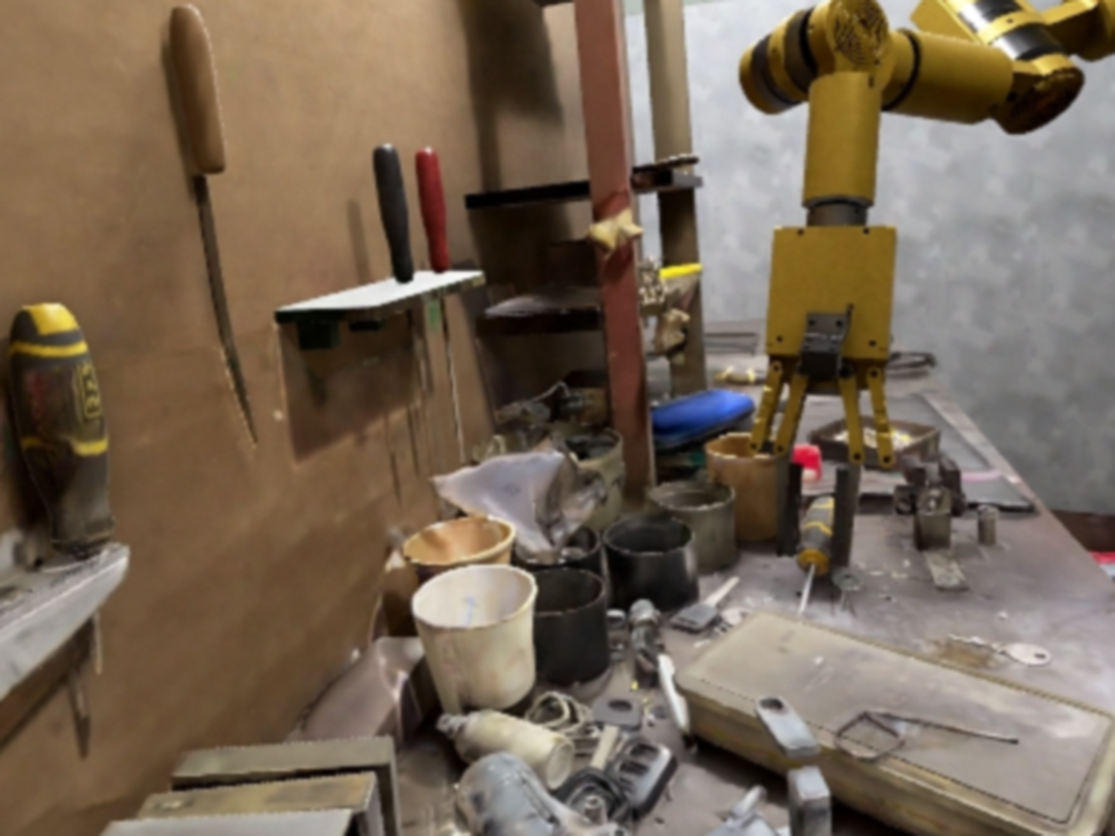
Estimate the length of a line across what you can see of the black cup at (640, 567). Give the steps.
Real size ~ 6.4 cm
Edge pixels: (607, 571), (696, 561)
Apparent size = sqrt((696 - 607)**2 + (571 - 561)**2) = 90 px
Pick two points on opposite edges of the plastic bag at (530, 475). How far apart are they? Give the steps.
Real size ~ 7.6 cm
Edge pixels: (495, 517), (563, 438)
Apparent size = sqrt((563 - 495)**2 + (517 - 438)**2) = 104 px
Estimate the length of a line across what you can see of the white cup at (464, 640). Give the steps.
Real size ~ 6.3 cm
Edge pixels: (420, 639), (532, 642)
Apparent size = sqrt((532 - 420)**2 + (642 - 639)**2) = 112 px
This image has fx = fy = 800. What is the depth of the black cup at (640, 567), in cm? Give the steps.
Depth = focal length * real size / apparent size = 800 * 6.4 / 90 = 56.9 cm
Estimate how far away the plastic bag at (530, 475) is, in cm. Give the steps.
Depth = focal length * real size / apparent size = 800 * 7.6 / 104 = 58.5 cm
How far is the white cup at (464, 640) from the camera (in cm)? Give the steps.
Depth = focal length * real size / apparent size = 800 * 6.3 / 112 = 45.0 cm
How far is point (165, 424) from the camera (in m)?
0.381
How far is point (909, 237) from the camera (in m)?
1.730
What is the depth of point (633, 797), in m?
0.396
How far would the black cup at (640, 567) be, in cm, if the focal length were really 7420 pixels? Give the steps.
Depth = focal length * real size / apparent size = 7420 * 6.4 / 90 = 527.6 cm
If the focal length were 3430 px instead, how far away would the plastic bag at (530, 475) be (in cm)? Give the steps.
Depth = focal length * real size / apparent size = 3430 * 7.6 / 104 = 250.7 cm
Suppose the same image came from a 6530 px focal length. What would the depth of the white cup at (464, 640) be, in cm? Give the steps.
Depth = focal length * real size / apparent size = 6530 * 6.3 / 112 = 367.3 cm
